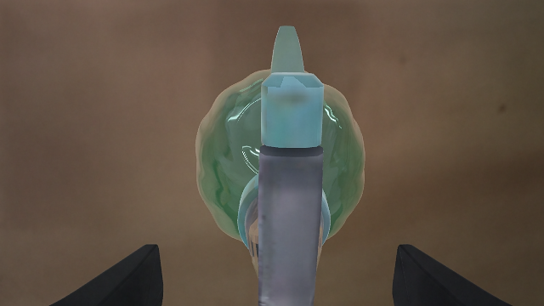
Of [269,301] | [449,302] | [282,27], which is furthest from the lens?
[282,27]

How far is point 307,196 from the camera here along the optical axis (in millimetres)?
108

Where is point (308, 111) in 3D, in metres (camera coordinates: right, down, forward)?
(0.007, -0.008, 0.099)

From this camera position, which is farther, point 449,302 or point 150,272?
point 150,272

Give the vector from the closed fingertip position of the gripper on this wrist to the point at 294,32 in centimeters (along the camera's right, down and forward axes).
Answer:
(0.6, -6.4, 4.4)

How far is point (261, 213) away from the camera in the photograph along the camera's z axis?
11.0cm

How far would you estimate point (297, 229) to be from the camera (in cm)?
11.2

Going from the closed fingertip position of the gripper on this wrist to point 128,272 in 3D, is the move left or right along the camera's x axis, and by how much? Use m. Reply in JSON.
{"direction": "left", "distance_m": 0.028}

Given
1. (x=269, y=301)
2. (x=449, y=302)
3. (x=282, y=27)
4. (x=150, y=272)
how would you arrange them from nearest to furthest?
(x=449, y=302), (x=150, y=272), (x=269, y=301), (x=282, y=27)

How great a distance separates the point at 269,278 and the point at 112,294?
0.154 feet

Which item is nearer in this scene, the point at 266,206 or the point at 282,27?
the point at 266,206

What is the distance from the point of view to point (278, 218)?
4.35 inches

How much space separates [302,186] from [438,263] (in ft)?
0.10

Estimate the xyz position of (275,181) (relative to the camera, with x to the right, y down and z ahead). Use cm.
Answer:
(0.1, 0.6, 10.6)

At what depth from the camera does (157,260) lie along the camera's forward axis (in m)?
0.11

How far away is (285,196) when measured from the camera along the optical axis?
0.353ft

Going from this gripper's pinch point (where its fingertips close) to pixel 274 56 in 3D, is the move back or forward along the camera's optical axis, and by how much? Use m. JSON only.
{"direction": "forward", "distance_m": 0.034}

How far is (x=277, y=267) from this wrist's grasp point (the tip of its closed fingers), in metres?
0.003

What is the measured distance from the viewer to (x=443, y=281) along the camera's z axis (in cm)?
8.7

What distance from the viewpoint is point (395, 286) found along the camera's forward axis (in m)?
0.12

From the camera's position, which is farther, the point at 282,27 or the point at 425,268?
the point at 282,27

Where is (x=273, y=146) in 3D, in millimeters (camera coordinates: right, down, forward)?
(0, -1, 102)

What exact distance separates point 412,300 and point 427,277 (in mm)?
11

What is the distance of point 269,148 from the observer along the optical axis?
10.5 centimetres
